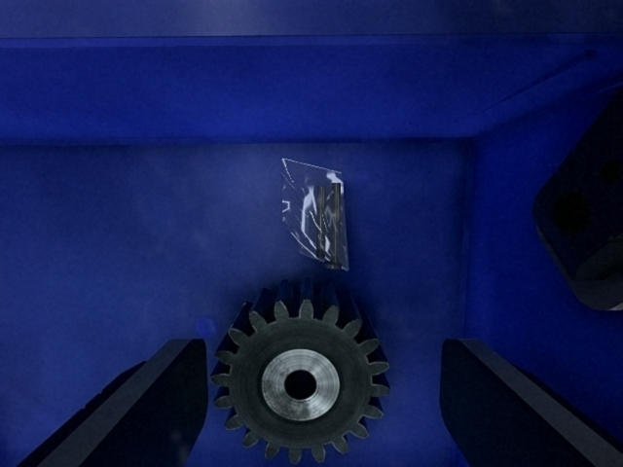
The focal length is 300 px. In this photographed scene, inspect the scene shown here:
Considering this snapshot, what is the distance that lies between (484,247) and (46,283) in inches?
5.70

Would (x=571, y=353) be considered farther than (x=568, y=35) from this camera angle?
Yes

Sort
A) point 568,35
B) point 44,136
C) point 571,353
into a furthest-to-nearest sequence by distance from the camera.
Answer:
point 44,136 > point 571,353 > point 568,35

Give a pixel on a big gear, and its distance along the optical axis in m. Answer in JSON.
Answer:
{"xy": [267, 356], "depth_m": 0.081}

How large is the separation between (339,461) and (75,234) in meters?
0.123

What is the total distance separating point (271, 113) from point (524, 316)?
0.080 meters

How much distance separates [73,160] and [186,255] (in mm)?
47

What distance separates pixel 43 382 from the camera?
0.350ft

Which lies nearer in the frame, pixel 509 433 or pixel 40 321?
pixel 509 433

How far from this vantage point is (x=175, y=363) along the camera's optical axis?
0.058 meters

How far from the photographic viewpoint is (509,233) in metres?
0.079

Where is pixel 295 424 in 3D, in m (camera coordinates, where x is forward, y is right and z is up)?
(0.084, -0.005, -0.054)

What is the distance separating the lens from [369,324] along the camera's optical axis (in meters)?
0.089

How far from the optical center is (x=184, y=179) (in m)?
0.097

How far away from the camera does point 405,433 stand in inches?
4.25

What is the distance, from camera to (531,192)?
7.1 centimetres

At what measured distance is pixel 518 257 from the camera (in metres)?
0.076

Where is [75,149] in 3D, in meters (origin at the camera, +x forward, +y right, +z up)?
(0.096, -0.077, 0.027)
